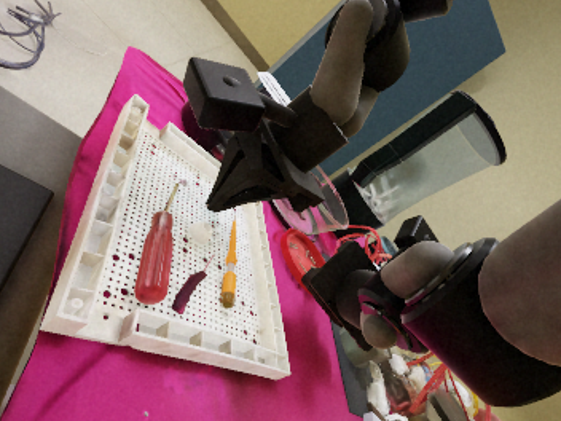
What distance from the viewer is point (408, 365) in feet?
1.471

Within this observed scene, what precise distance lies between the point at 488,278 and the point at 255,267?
9.22 inches

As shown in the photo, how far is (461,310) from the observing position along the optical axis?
0.129 m

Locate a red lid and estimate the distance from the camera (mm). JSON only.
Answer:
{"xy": [303, 241], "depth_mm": 481}

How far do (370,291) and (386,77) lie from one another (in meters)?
0.172

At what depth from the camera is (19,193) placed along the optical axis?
0.939ft

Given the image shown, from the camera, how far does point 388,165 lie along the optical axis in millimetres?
587

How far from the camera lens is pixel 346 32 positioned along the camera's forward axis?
22.8 cm

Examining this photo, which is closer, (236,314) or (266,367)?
(266,367)

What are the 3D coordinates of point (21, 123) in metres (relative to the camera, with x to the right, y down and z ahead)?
(-0.279, -0.091, 0.342)

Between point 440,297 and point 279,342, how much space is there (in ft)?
0.574

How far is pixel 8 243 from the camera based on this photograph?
254 mm

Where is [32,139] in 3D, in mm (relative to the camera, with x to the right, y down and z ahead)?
(-267, -74, 341)

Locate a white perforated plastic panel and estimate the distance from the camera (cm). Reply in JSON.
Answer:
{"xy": [219, 345], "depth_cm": 22.2}

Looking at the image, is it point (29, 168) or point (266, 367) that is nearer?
point (266, 367)

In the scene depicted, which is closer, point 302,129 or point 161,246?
point 161,246

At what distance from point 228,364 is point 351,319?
0.120 m

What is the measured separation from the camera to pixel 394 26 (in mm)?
227

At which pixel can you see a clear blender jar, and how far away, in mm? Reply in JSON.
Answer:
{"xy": [423, 147], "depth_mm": 576}

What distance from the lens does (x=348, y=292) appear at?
0.919 ft
